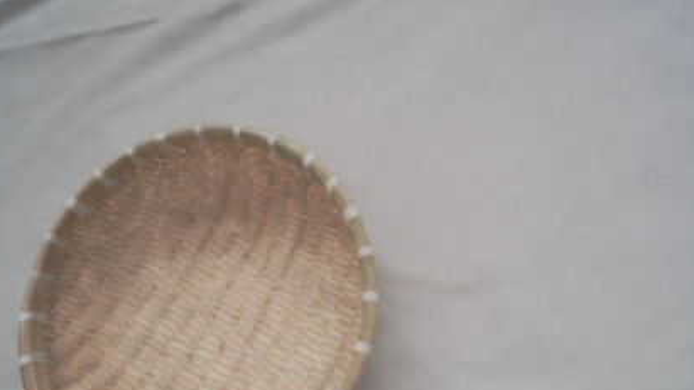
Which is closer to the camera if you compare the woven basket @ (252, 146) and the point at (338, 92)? The woven basket @ (252, 146)
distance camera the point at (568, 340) 32.8cm
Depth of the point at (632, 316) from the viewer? 32.8cm
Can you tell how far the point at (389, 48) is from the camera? 47.2cm
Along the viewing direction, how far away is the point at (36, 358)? 30.7cm
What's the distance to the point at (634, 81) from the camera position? 41.0cm
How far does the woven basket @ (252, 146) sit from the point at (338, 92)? 14.4cm
